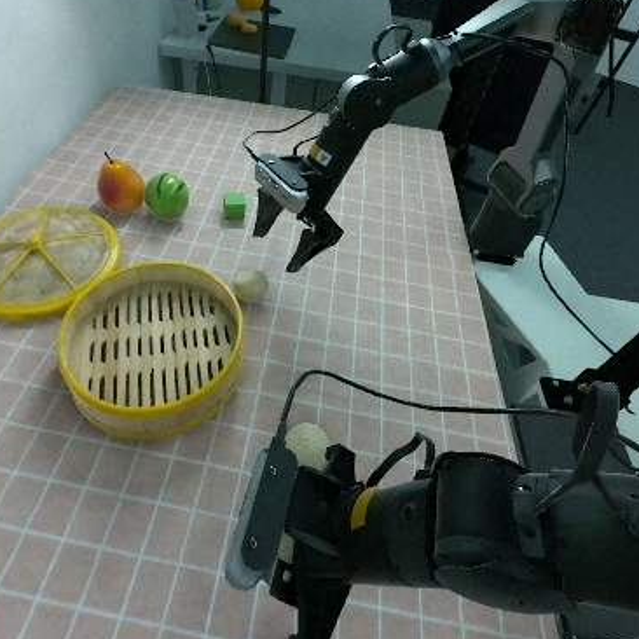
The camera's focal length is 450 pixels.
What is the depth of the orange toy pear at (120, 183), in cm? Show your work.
Physical span ≈ 8.0 cm
Edge pixels: (108, 209), (129, 166)
Span in the image = sqrt((129 - 108)^2 + (209 - 166)^2) = 48 px
Depth = focal length * physical span / span in the image = 450 * 8.0 / 48 = 75.0 cm
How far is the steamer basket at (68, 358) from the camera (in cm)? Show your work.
Physical span ≈ 21.7 cm
Edge pixels: (57, 350), (242, 350)
Span in the image = 242 - 57 = 185 px
Depth = focal length * physical span / span in the image = 450 * 21.7 / 185 = 52.8 cm
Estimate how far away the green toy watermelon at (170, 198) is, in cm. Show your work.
Physical span ≈ 7.3 cm
Edge pixels: (145, 186), (186, 206)
Span in the image = sqrt((186 - 145)^2 + (206 - 186)^2) = 46 px
Depth = focal length * physical span / span in the image = 450 * 7.3 / 46 = 71.4 cm
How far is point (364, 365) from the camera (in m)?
0.612
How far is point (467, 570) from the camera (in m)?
0.217
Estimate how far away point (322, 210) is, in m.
0.594
